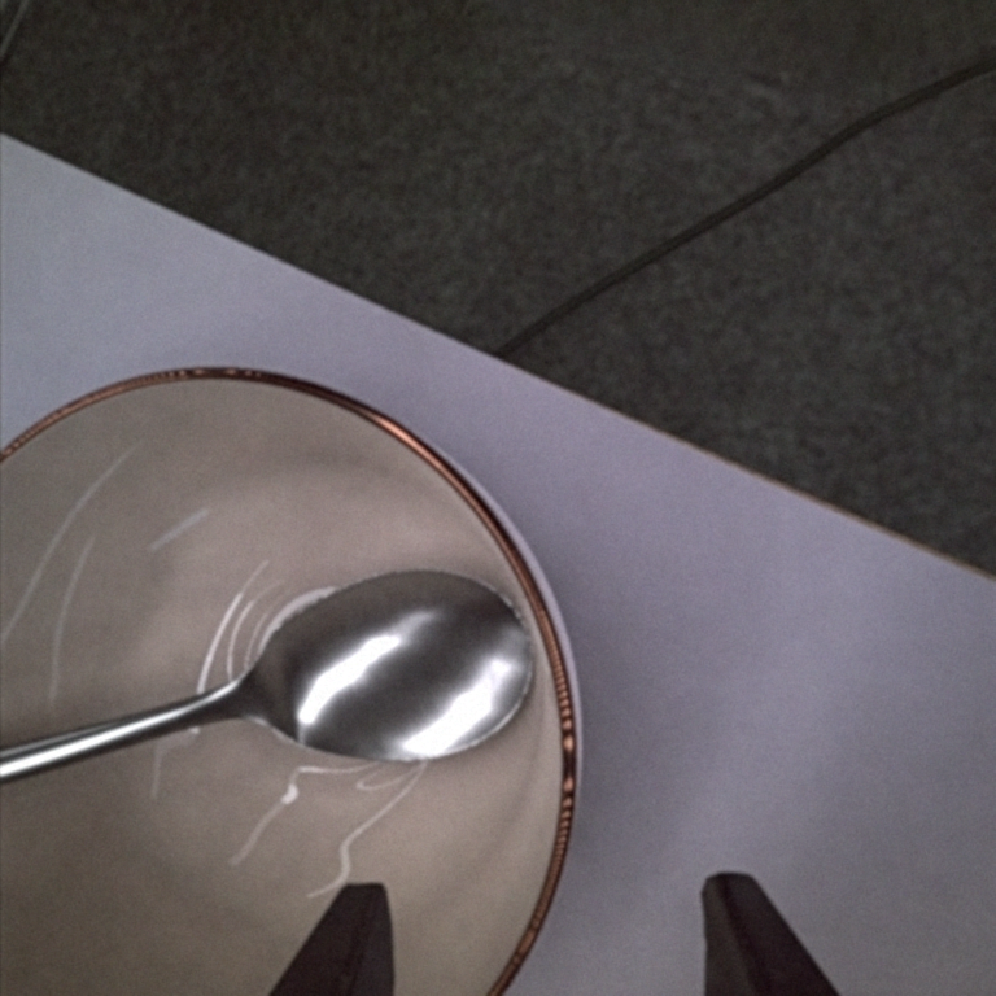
fingers closest to pixel column 317, row 716 or pixel column 566, row 501: pixel column 317, row 716
hand lateral shift for the silver metal spoon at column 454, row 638: left: 1.5cm
sideways offset of pixel column 204, row 322 from fingertips: left: 7.9cm
fingers to the silver metal spoon forward along the gripper's axis: 6.4cm
forward reach from the gripper tips to pixel column 204, row 322: 13.1cm
vertical gripper jog to pixel column 204, row 322 in wrist frame: up: 3.3cm
